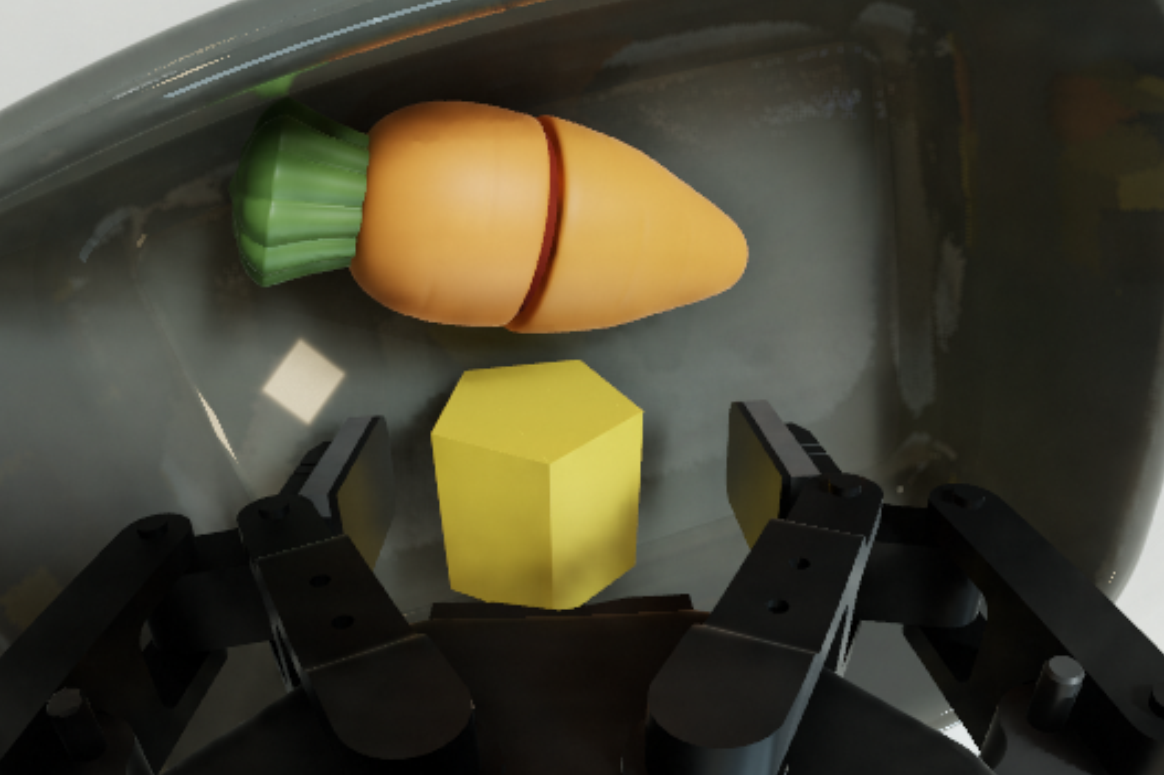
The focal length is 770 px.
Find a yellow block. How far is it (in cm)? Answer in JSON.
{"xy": [566, 500], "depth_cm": 13.8}
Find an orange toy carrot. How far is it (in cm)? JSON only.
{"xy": [621, 243], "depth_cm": 11.8}
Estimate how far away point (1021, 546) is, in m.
0.088
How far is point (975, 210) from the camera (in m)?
0.150
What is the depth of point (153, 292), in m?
0.144
